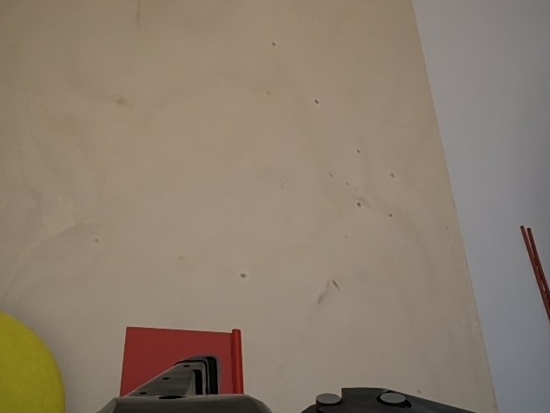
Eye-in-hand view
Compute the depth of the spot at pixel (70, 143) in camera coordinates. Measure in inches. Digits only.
13
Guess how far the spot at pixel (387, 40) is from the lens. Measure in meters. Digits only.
0.42
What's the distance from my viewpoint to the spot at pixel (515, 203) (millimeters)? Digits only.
376
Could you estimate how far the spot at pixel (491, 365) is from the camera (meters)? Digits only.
0.32
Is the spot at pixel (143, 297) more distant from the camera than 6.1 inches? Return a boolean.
True
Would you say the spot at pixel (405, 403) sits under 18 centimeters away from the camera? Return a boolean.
True
